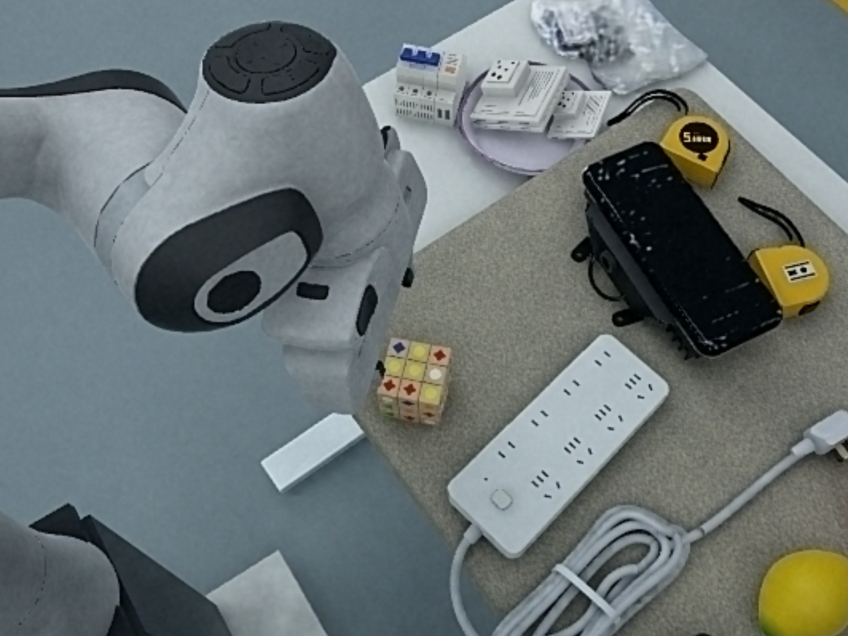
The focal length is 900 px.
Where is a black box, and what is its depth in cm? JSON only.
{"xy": [659, 246], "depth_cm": 85.2}
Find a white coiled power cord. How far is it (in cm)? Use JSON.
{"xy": [595, 632], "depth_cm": 73.3}
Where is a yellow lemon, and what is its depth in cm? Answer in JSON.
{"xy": [810, 584], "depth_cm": 70.7}
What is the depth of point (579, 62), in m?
1.096
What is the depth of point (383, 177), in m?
0.554
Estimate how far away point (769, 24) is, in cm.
209.0
